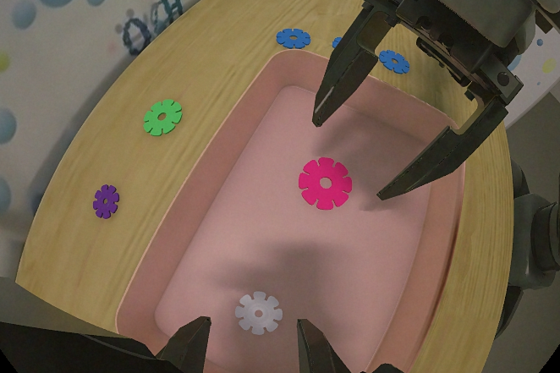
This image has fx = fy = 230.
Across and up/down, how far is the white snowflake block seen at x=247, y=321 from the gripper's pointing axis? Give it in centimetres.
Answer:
1.0 left, 3.4 down
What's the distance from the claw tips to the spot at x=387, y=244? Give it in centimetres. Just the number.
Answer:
11.3
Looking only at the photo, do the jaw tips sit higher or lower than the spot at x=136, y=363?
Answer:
higher
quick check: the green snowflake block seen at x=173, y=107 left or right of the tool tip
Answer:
left
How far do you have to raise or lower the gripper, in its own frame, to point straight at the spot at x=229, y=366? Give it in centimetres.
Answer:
6.9 down
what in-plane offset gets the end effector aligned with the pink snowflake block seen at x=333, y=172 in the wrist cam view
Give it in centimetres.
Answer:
5.4 right, 5.9 up
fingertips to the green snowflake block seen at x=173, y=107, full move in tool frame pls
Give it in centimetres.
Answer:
9.0 left, 11.7 up, 12.4 forward
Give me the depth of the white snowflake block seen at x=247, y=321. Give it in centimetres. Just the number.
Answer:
12.9
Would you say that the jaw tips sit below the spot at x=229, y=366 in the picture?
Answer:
no
